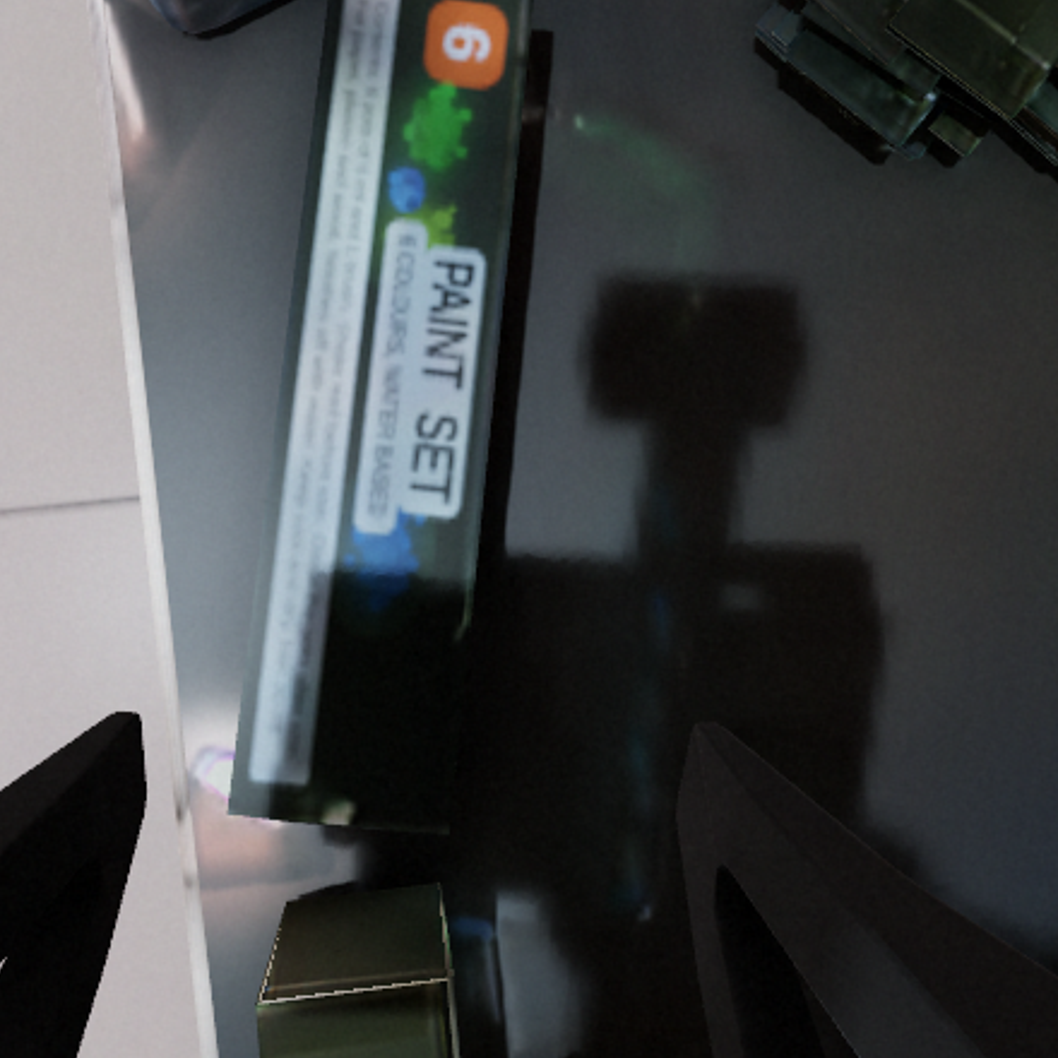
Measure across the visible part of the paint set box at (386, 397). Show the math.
Physical size ≈ 4.2 cm
Edges: (281, 384), (492, 410)
Apparent size = √((492 − 281)² + (410 − 384)²) = 213 px
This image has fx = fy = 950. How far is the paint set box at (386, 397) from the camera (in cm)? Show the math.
Distance from the camera = focal length × physical size ÷ apparent size = 950 × 4.2 ÷ 213 = 18.7 cm
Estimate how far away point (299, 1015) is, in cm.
17.0
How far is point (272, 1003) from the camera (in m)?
0.170
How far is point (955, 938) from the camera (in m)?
0.066
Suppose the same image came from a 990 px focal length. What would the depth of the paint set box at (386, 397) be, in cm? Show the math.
Distance from the camera = focal length × physical size ÷ apparent size = 990 × 4.2 ÷ 213 = 19.5 cm
